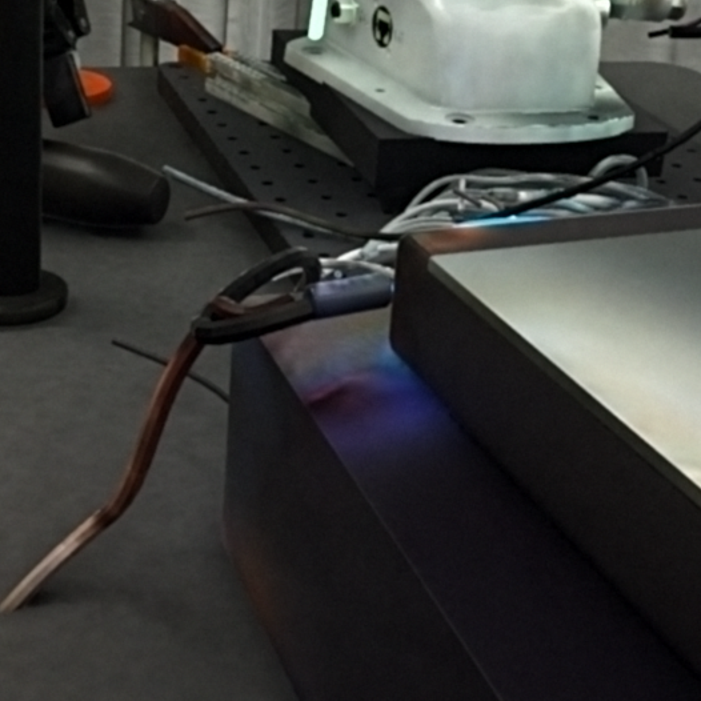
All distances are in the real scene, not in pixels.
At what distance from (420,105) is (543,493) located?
0.444m

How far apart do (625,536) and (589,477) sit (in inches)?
0.72

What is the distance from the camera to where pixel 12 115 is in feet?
2.133

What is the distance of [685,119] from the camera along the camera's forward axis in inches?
41.31

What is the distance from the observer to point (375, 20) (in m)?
0.839

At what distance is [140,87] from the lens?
1.020m

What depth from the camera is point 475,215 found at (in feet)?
2.537

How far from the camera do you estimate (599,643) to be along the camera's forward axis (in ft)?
1.141

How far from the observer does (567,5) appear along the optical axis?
2.617 feet

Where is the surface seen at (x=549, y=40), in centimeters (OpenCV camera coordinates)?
(10.5, -16.4, 79.2)

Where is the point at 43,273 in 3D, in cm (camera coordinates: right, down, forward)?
(-14.0, -3.6, 71.1)

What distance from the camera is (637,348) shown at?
0.383 meters
